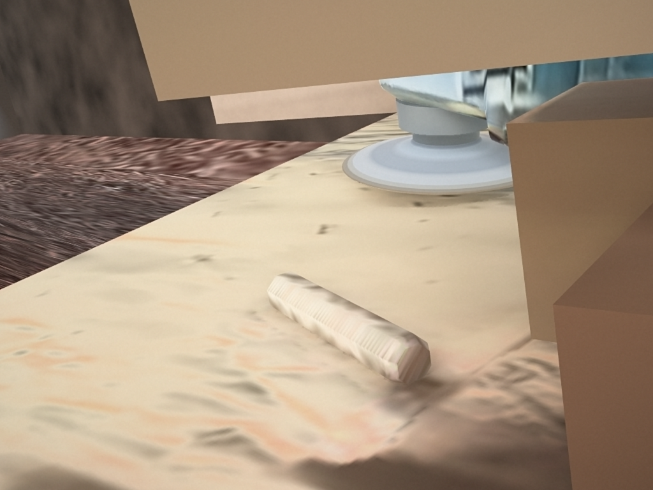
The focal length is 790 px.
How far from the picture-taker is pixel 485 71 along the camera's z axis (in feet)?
0.98

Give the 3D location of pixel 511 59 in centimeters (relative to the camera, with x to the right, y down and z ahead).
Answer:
(2.2, -2.2, 9.2)

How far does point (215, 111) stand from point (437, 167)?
14.45 inches

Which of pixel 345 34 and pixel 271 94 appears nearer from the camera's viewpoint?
pixel 345 34

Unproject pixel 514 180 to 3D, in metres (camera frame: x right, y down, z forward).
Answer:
(0.041, -0.014, 0.171)

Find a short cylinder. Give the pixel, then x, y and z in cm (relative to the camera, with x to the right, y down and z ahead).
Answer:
[407,357], at (1.9, 2.7, 18.7)

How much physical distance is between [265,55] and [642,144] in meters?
0.08

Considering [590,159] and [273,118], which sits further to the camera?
[273,118]

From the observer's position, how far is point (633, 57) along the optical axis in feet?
0.90

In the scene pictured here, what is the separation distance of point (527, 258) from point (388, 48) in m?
0.09

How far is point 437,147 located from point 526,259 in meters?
0.17

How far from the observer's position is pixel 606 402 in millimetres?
88

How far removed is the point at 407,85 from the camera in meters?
0.33

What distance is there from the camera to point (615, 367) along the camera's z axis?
86mm

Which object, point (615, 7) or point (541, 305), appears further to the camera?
point (541, 305)

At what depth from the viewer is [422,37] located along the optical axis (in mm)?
97

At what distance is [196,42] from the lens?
0.12 meters

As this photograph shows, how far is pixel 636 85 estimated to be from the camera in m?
0.18
